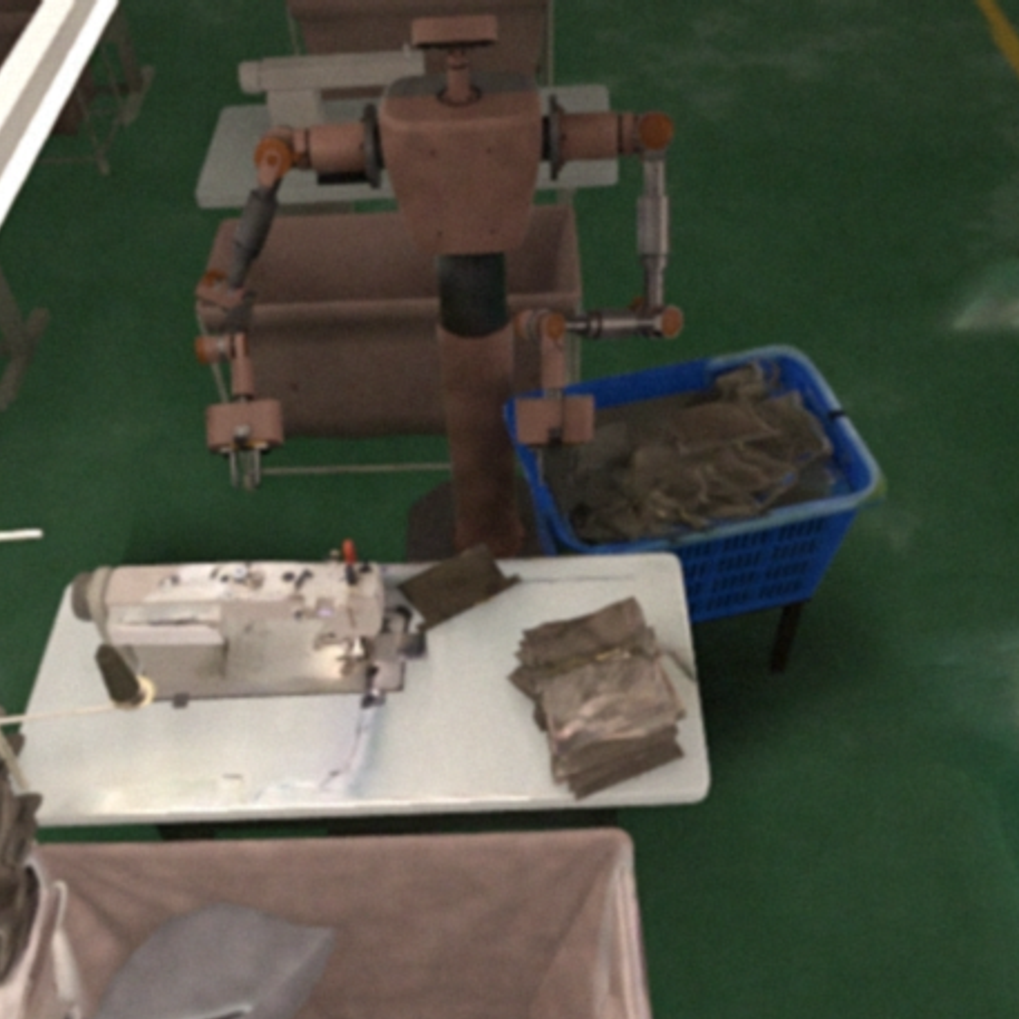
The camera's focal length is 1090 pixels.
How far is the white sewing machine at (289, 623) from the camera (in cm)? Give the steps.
Physical span ~ 54.9 cm
Endpoints: (96, 628), (405, 621)
Span in pixels = sqrt((405 - 96)**2 + (628 - 621)**2) = 309 px
Depth = focal length * physical span / span in pixels = 1090 * 54.9 / 309 = 193.7 cm
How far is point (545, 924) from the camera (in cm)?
196.0
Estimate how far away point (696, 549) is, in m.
2.26
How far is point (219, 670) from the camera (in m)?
1.99
